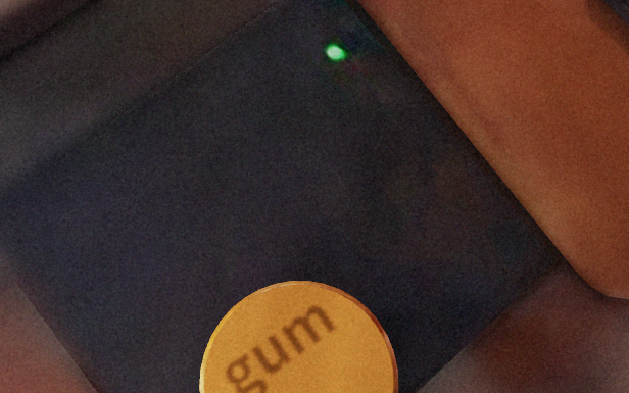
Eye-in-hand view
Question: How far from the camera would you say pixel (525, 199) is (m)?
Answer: About 0.313 metres

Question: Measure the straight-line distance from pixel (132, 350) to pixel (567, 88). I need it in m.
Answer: About 0.217 metres

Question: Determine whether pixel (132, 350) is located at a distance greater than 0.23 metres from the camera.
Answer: Yes

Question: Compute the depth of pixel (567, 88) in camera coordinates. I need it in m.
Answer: About 0.216 metres

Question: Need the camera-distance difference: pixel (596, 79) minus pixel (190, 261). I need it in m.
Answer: About -0.110 metres

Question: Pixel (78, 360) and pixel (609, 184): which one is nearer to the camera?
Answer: Pixel (609, 184)

